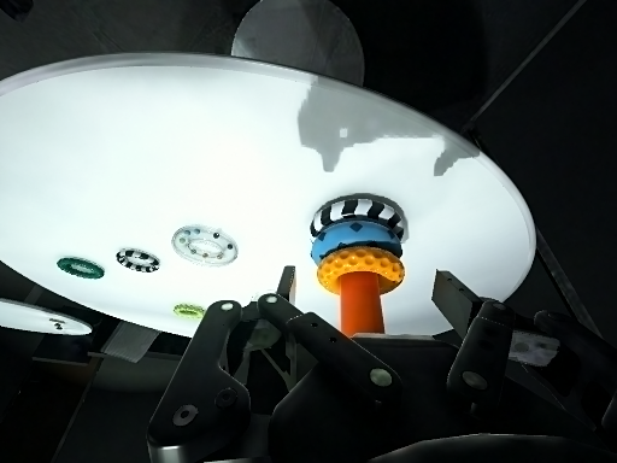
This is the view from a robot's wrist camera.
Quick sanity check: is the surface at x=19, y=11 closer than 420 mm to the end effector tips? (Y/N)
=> Y
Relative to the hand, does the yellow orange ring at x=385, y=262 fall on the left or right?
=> right
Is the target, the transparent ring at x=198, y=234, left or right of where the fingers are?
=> left
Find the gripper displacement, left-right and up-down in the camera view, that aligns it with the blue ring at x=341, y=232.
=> 6 mm left, 5 mm up
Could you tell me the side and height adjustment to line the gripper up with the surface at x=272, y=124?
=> 66 mm left, 99 mm up
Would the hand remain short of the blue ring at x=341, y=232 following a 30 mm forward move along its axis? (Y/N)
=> Y
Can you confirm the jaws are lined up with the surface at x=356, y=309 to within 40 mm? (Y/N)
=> N
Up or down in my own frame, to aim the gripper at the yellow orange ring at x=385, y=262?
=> down
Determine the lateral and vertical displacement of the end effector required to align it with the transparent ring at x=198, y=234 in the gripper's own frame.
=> 171 mm left, 15 mm down
